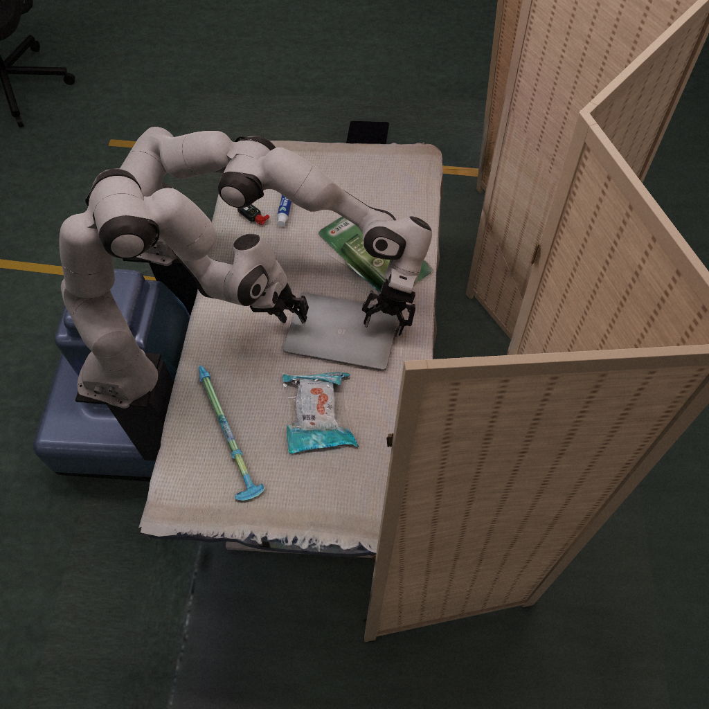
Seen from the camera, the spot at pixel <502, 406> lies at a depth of 1.09 m.
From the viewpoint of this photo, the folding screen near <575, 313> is 1.44 m away.
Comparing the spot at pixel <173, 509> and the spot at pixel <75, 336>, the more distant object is the spot at pixel <75, 336>.
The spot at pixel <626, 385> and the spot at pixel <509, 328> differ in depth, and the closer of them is the spot at pixel <626, 385>.
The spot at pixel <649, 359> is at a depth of 0.97 m.
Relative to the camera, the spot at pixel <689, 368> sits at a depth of 1.02 m.
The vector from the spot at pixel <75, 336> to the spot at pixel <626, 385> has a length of 1.70 m.
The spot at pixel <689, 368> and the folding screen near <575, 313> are 0.44 m apart.
